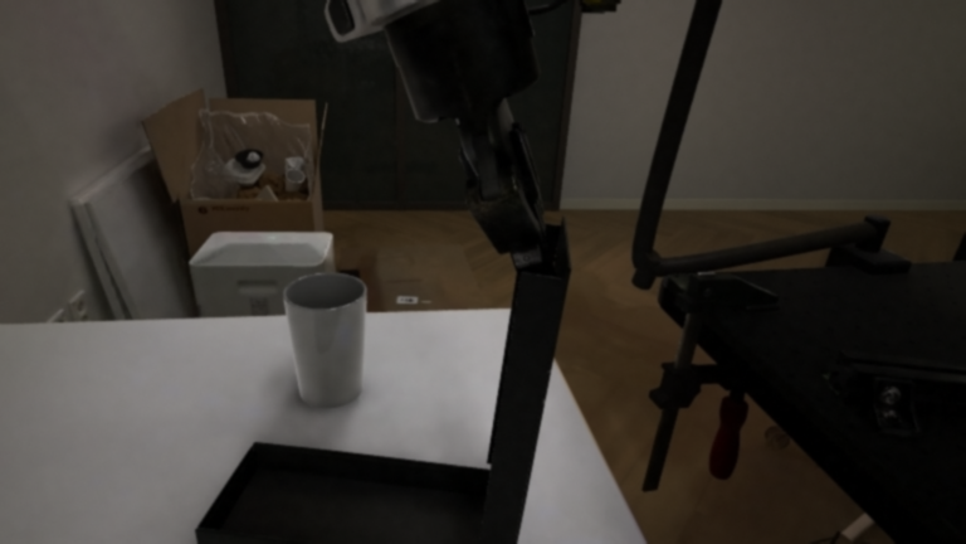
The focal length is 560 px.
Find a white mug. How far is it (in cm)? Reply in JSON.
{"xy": [338, 380], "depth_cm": 59.3}
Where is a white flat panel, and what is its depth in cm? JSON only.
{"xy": [91, 244], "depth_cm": 156.7}
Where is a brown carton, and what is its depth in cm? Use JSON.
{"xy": [258, 166], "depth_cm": 204.1}
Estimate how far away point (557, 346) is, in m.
2.09
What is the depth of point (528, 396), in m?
0.35
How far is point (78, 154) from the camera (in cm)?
155.8
